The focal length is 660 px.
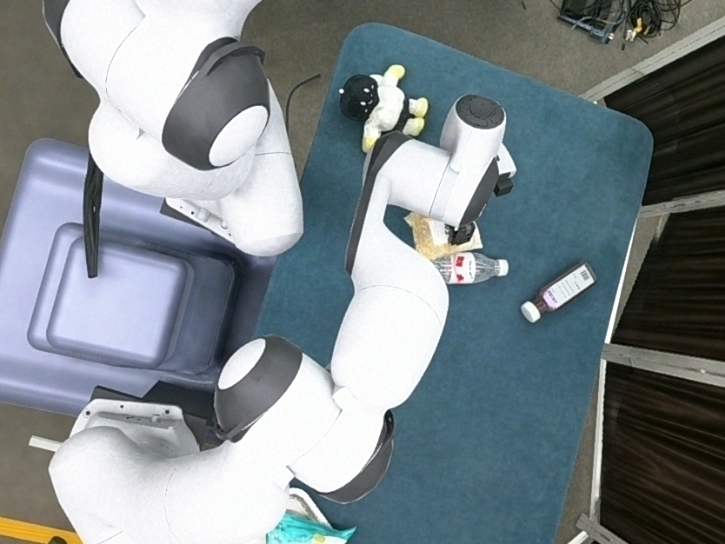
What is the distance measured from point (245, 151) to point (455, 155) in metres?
0.384

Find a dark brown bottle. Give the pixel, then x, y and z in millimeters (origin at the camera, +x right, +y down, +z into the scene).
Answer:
(582, 278), at (449, 13, 1322)

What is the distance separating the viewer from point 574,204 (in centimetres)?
137.1

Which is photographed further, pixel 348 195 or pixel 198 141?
pixel 348 195

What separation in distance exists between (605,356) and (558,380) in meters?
0.820

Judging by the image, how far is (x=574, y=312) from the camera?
1365mm

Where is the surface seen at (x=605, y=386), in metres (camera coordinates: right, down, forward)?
(0.781, 0.367, 2.082)

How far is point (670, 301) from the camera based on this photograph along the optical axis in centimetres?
183.3

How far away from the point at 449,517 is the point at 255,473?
74.8 centimetres

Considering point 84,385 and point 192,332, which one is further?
point 84,385

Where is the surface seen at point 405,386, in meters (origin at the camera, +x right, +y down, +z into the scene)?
(0.045, 0.118, 0.677)

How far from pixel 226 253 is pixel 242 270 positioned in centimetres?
5.6

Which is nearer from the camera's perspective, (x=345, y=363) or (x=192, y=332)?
(x=345, y=363)

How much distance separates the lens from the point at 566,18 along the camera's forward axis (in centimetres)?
215.3

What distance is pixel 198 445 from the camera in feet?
3.966

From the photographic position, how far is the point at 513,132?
1351 millimetres

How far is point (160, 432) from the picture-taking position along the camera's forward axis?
1112 millimetres

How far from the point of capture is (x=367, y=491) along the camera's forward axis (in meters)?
0.717
